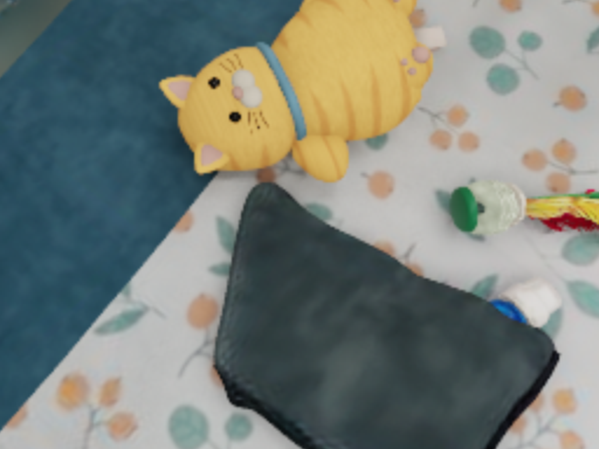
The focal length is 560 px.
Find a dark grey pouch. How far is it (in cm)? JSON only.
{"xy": [288, 351], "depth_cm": 43.2}
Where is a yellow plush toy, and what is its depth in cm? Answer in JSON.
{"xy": [251, 94], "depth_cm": 41.2}
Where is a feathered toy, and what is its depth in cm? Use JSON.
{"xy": [485, 204], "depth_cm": 44.5}
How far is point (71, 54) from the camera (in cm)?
52.5
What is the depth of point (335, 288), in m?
0.45
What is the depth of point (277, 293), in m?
0.45
